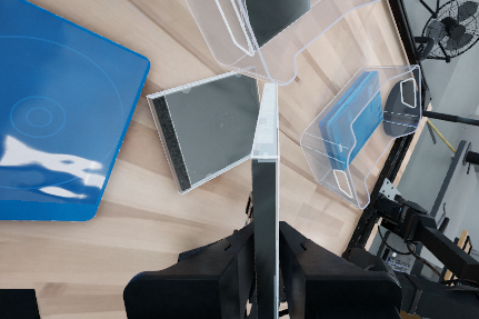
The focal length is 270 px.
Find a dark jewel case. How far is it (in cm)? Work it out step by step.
Position in the image: (269, 220)
Edges: (253, 218), (278, 218)
Apparent size = 278 − 253 = 25 px
True size ≈ 1.0 cm
Depth = focal length × true size / apparent size = 270 × 1.0 / 25 = 10.8 cm
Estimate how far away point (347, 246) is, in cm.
75.5
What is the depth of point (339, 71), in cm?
51.5
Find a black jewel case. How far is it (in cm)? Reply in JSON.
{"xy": [226, 129], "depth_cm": 35.4}
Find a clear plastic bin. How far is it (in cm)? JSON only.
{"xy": [336, 131], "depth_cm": 44.5}
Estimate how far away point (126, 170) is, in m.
0.290
